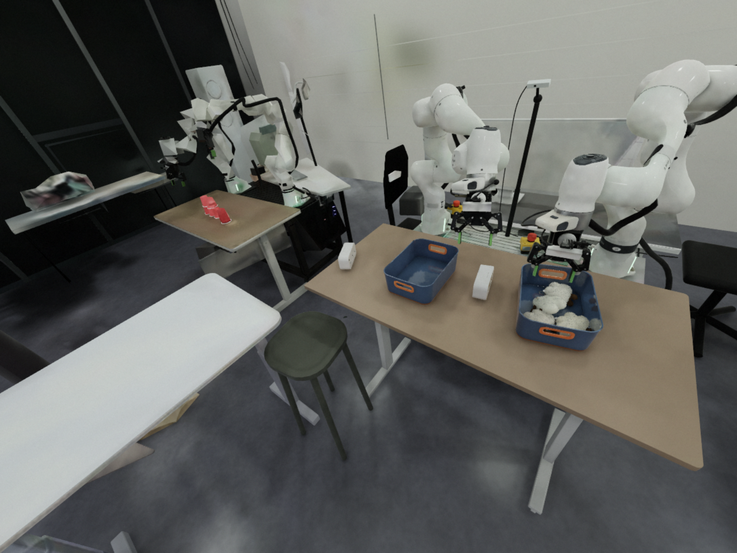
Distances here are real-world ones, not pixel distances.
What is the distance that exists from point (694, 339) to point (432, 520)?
6.084 feet

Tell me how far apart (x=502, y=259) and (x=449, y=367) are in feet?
2.95

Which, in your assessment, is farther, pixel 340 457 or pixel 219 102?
pixel 219 102

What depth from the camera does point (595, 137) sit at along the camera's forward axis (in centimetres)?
134.5

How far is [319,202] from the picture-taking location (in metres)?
2.37

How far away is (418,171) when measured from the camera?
144.4cm

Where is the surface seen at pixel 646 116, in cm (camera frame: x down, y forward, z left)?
(-41.3, 73.2, -71.5)

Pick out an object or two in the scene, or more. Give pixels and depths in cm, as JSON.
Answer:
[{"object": "tall grey stool", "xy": [321, 334], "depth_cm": 121.0}, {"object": "white rounded box", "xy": [486, 280], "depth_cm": 98.4}, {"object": "blue basket", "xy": [431, 275], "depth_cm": 113.5}, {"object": "office chair", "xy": [706, 274], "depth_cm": 152.6}, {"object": "white plush toy", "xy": [561, 292], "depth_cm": 91.8}]

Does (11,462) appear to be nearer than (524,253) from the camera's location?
Yes

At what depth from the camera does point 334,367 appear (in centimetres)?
190.8

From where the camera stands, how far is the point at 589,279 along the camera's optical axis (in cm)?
90.1

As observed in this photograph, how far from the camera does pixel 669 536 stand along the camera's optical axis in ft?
3.64

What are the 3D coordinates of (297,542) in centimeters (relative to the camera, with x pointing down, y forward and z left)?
(115.1, 123.1, 30.8)

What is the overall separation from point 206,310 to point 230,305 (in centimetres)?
9.8

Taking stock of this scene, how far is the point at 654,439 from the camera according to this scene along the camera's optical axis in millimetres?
618

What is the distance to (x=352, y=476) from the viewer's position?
139.8 centimetres

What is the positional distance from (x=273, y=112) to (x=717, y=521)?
3.03 metres

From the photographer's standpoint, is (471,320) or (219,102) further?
(219,102)
